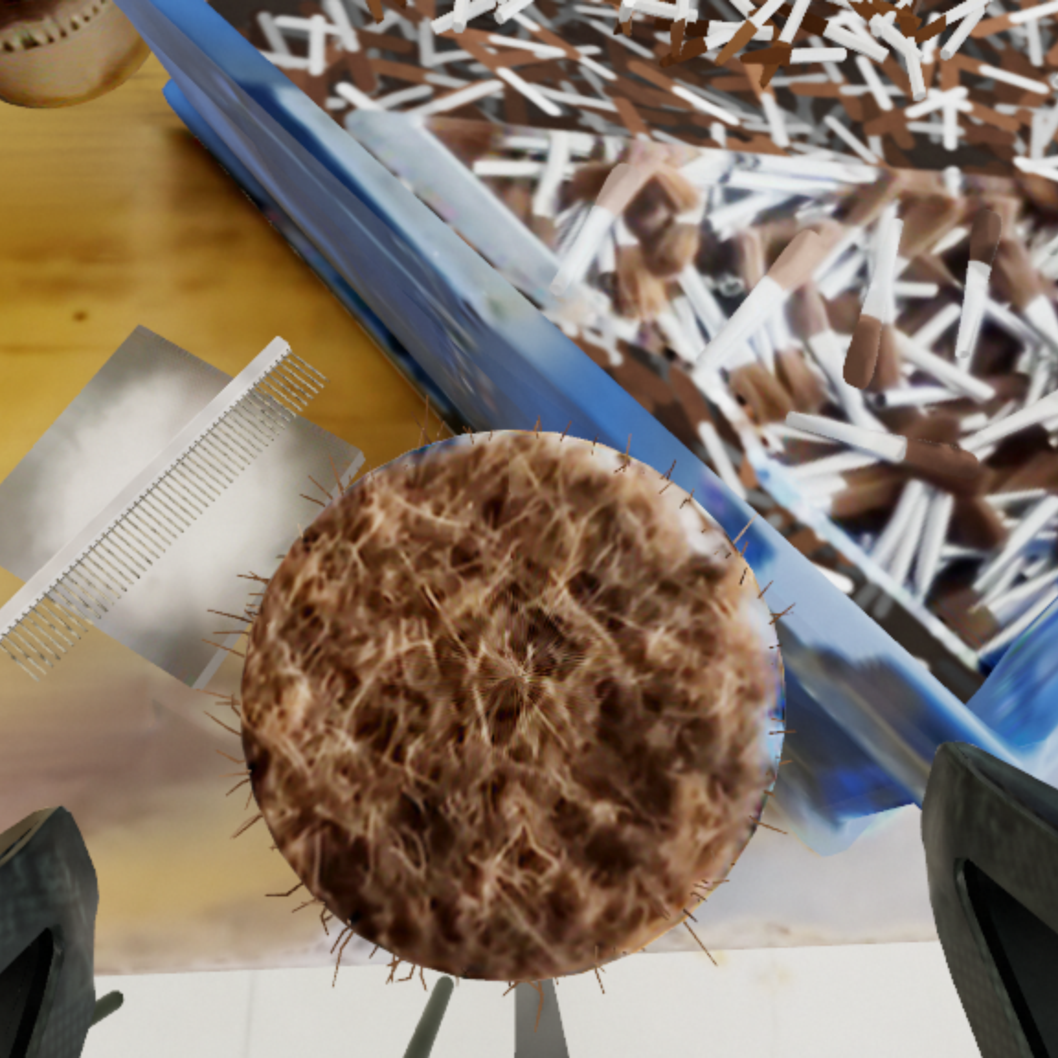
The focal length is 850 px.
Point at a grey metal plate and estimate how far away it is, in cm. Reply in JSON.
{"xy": [206, 557], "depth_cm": 30.9}
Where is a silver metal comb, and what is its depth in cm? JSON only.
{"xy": [127, 504], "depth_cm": 30.9}
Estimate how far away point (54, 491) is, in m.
0.316
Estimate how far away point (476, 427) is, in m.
0.325
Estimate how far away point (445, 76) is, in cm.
25.5
